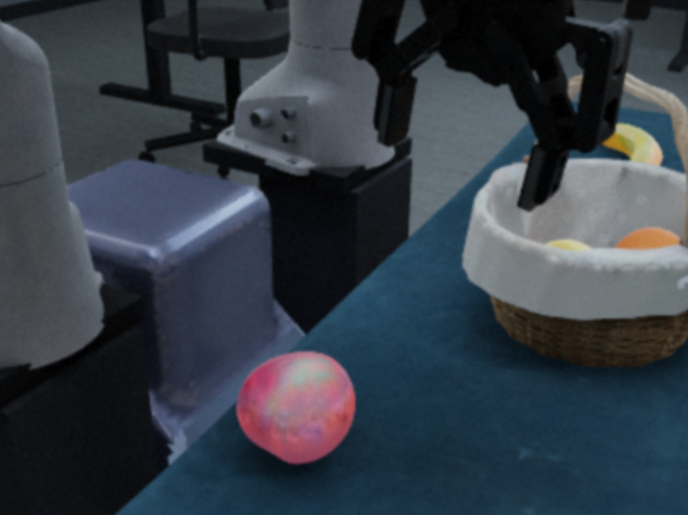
Query: Out of the basket and the pink peach, which one is the farther away?
Options: the basket | the pink peach
Result: the basket
Query: Give your best guess for how wide the pink peach is.
Options: 3.5 cm | 16.3 cm | 34.8 cm | 7.6 cm
Result: 7.6 cm
Query: Say how far the pink peach seen at (302, 388) is from the basket seen at (557, 288).
Options: 21.1 cm | 32.6 cm | 50.4 cm | 78.1 cm
Result: 21.1 cm
